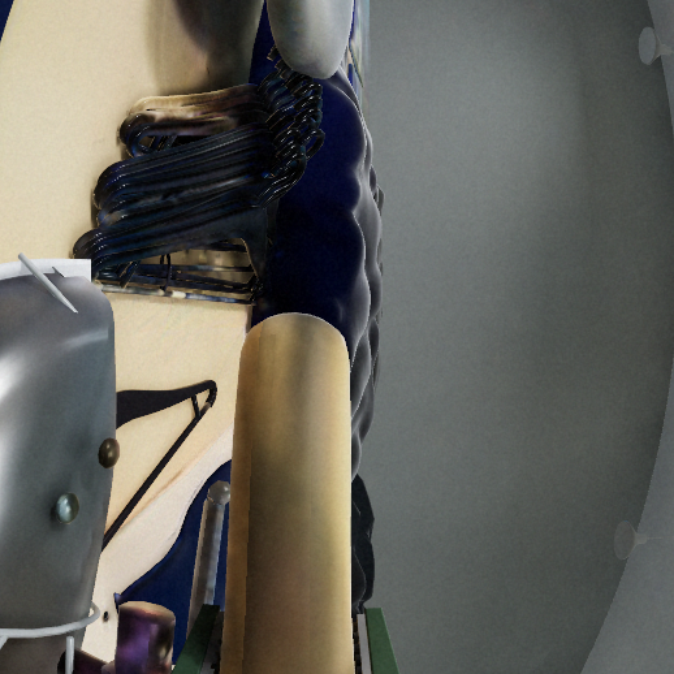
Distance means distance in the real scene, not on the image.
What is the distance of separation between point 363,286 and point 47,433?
70.4cm

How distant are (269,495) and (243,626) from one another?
3.1 cm

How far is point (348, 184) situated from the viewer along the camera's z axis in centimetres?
66.9

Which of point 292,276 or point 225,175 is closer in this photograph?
point 225,175

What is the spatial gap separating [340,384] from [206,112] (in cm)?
37.4

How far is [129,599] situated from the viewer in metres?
0.34

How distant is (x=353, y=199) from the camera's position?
26.96 inches

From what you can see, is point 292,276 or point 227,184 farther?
point 292,276

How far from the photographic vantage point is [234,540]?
9.4 centimetres

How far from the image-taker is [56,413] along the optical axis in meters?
0.11

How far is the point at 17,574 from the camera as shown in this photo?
87 mm

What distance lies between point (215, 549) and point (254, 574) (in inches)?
2.19

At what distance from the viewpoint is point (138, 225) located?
0.31m

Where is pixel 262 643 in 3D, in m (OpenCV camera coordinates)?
(-0.015, 0.064, 0.078)

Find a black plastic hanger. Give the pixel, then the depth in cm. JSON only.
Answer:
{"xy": [129, 406], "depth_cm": 34.8}

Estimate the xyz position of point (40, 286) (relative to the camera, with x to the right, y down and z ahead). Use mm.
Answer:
(-98, -16, 126)

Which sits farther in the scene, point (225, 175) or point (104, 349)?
point (225, 175)

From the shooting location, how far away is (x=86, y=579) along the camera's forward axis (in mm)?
121
